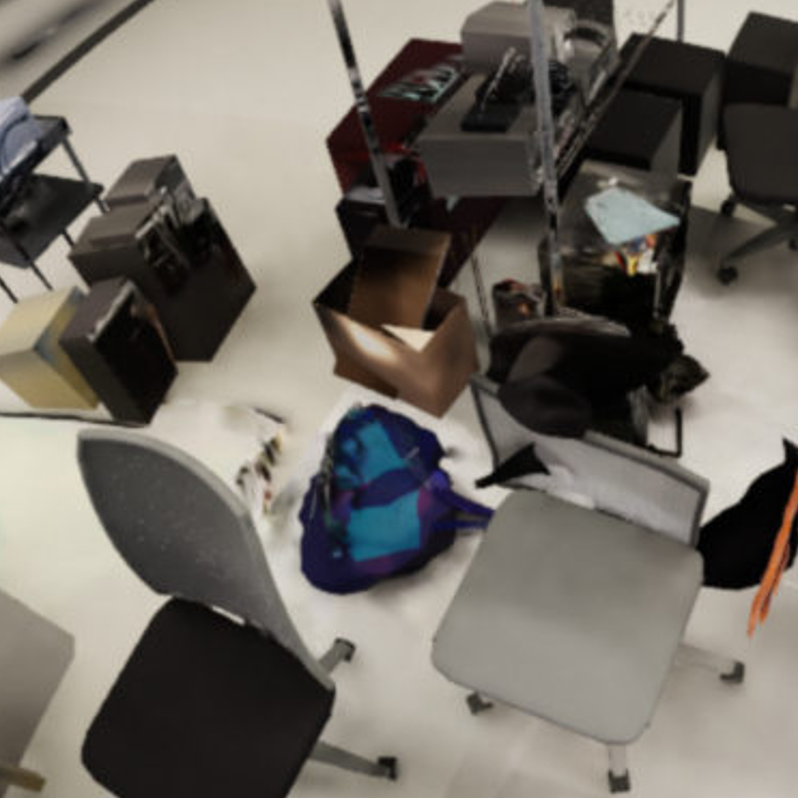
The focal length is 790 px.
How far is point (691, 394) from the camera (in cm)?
231.4
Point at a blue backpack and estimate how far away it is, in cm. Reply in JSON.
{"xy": [364, 506], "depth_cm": 211.0}
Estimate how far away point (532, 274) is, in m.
2.62
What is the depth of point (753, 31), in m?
2.57
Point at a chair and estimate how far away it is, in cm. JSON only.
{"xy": [568, 577], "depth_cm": 156.9}
